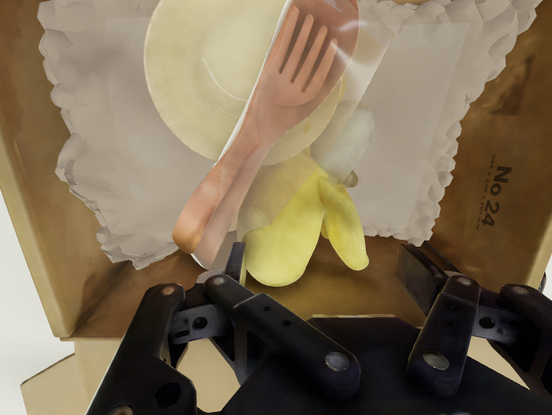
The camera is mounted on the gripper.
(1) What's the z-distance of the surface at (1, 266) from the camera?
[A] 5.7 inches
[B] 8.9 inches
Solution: B
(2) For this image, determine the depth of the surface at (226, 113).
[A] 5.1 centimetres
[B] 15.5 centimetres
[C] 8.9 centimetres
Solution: B
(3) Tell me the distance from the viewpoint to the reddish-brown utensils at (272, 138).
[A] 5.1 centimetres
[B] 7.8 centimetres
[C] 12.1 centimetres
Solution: C
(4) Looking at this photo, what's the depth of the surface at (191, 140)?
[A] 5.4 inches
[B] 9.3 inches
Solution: A
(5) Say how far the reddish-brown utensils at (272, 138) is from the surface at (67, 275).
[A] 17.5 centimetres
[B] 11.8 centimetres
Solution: B
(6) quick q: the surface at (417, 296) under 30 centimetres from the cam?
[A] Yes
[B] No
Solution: A
